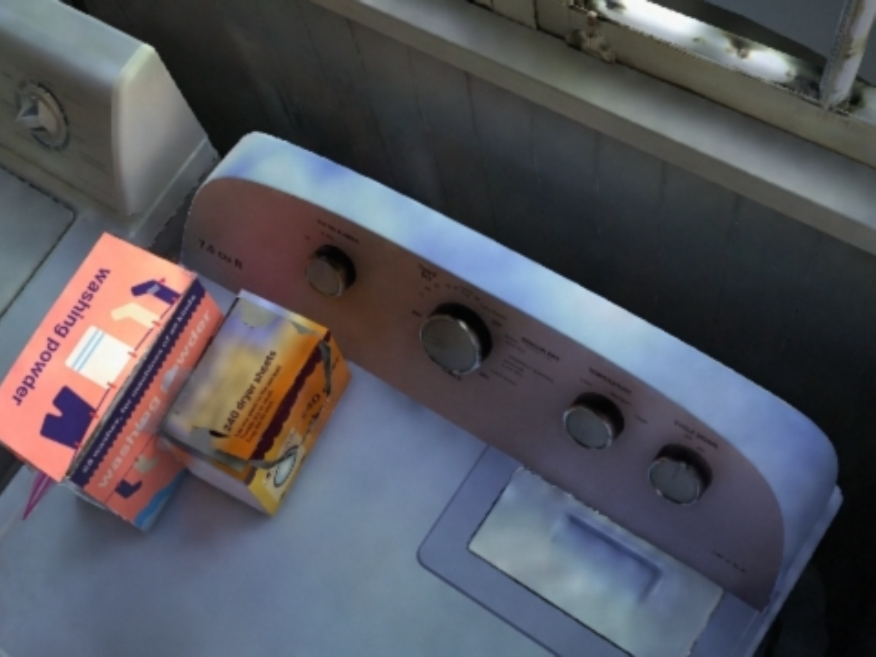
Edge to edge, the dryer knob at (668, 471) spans 5.1 cm.
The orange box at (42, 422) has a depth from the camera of 107.4 cm.
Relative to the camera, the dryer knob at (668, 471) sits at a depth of 102.5 cm.
